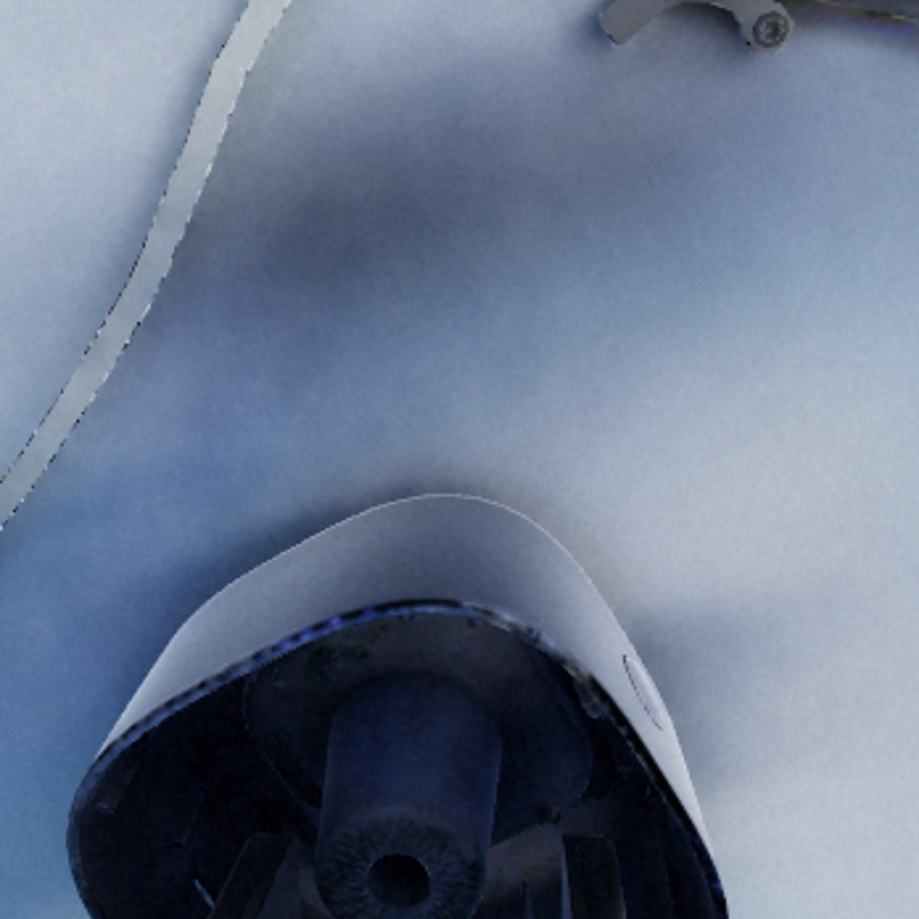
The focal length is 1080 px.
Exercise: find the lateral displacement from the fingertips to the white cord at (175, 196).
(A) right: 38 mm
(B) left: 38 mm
(B)

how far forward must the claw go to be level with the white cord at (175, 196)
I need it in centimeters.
0.6 cm

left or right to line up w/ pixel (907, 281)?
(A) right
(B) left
(A)

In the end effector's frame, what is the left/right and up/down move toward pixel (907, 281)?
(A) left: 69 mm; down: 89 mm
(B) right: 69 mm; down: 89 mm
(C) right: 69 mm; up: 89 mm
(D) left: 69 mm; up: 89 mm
(C)

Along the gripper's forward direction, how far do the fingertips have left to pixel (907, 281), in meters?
0.015 m

